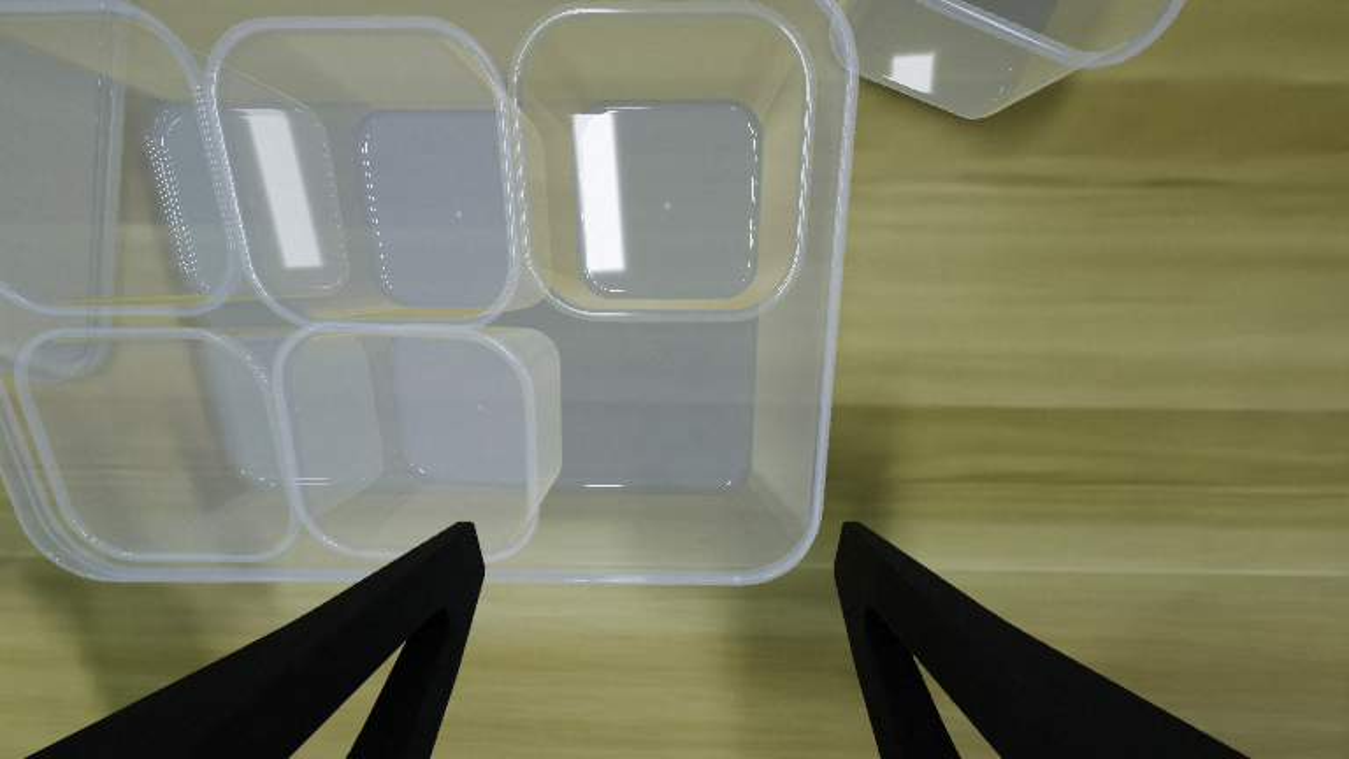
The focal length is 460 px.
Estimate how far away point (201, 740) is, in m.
0.039
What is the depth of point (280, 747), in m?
0.047
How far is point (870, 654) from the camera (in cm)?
7.6
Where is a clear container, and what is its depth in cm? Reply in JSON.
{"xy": [385, 120], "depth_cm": 18.5}
